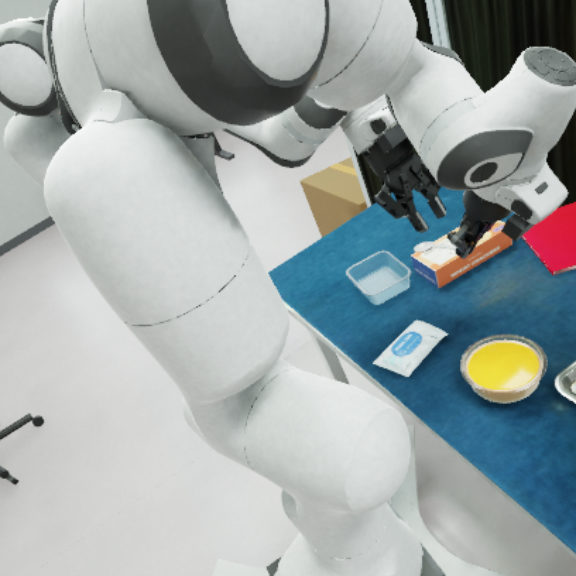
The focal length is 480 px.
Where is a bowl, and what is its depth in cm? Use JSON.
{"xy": [507, 359], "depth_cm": 79.5}
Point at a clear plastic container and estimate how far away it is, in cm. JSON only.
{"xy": [383, 271], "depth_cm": 116.9}
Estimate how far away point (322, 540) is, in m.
0.525
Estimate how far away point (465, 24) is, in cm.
114.8
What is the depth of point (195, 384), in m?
0.356
